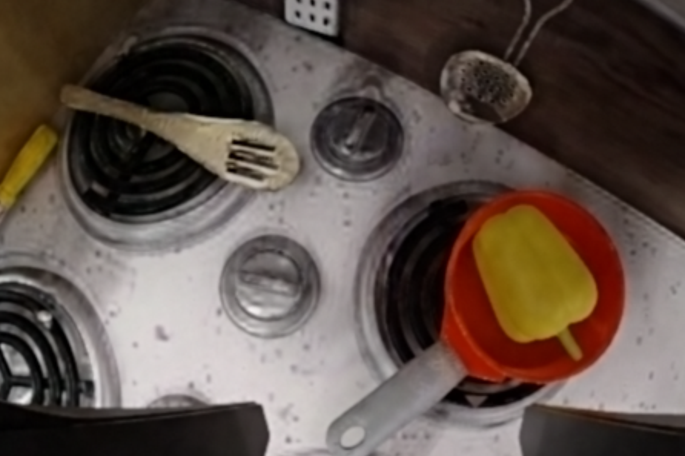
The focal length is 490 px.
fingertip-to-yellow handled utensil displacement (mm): left 226, up 11 and forward 132
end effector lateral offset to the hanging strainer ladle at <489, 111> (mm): right 47
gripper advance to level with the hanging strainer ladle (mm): 185
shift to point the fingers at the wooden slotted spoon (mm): left 115 and up 29
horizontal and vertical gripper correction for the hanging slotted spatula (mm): left 61 and up 91
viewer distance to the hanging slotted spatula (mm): 244
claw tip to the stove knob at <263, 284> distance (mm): 136
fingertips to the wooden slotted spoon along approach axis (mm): 158
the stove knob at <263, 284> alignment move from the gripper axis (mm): left 65 and down 35
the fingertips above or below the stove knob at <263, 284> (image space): below
